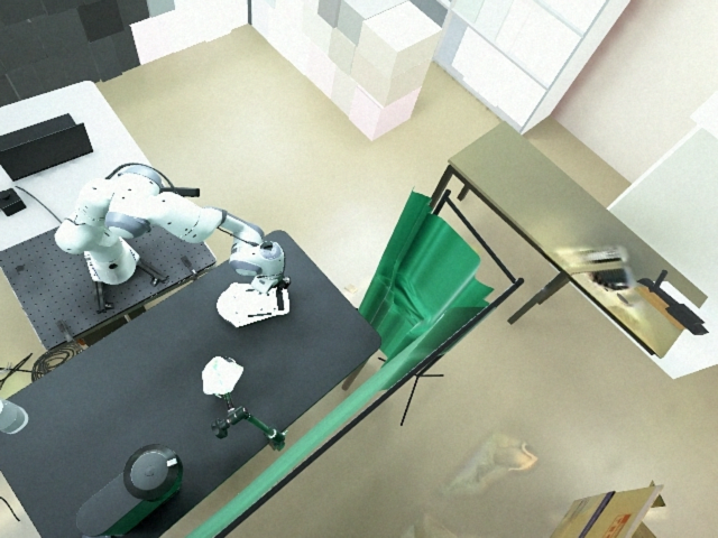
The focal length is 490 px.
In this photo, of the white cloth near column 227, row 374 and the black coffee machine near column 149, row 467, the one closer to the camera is the black coffee machine.
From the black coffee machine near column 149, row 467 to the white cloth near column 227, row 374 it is 0.38 m.
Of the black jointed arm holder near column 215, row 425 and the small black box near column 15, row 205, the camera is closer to the black jointed arm holder.
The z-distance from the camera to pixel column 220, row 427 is 1.57 m.
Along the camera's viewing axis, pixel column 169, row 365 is 1.83 m out.
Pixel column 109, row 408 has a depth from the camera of 1.72 m.
